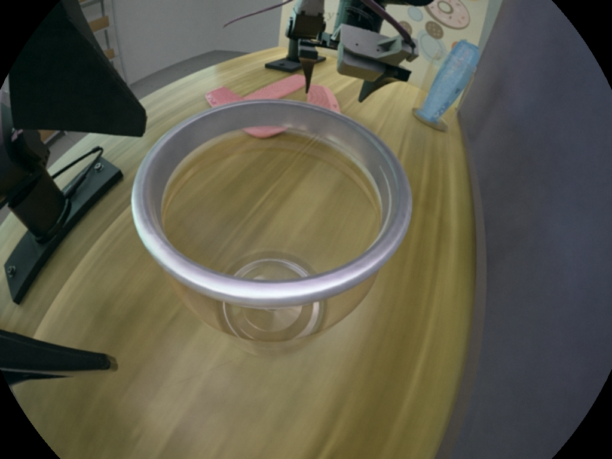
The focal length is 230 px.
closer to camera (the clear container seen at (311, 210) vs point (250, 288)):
point (250, 288)
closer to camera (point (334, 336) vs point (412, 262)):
point (334, 336)
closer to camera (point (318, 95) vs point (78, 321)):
point (78, 321)
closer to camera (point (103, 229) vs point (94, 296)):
point (94, 296)
